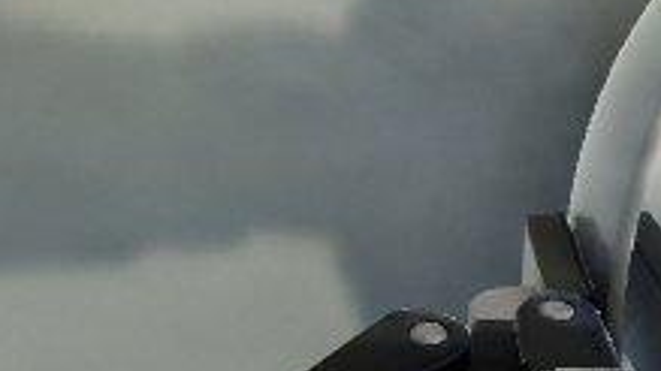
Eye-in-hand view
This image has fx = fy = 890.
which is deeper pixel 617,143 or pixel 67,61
Pixel 67,61
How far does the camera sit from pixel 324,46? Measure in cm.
17.4 centimetres
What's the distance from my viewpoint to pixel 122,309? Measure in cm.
18.3 centimetres
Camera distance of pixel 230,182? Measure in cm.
17.9 centimetres
